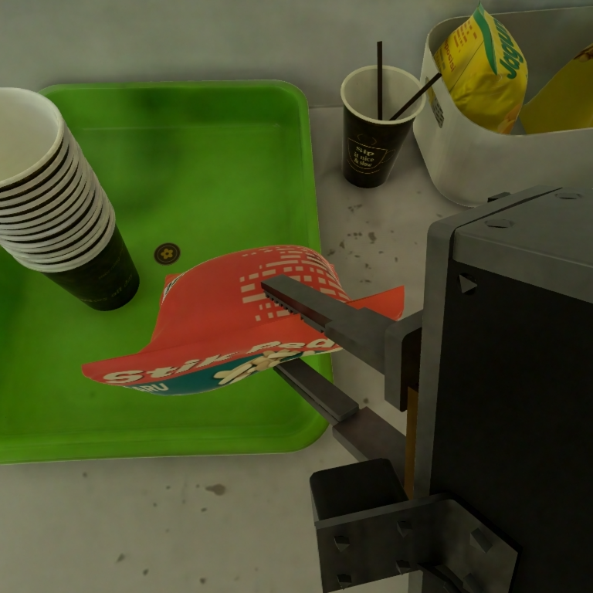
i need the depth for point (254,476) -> 30.8 centimetres.
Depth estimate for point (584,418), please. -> 6.9 centimetres.
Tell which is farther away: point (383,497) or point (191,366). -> Point (191,366).
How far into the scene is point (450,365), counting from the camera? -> 9.1 centimetres.
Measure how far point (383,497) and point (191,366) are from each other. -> 10.3 centimetres.
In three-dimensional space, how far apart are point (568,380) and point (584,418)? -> 0.7 centimetres.
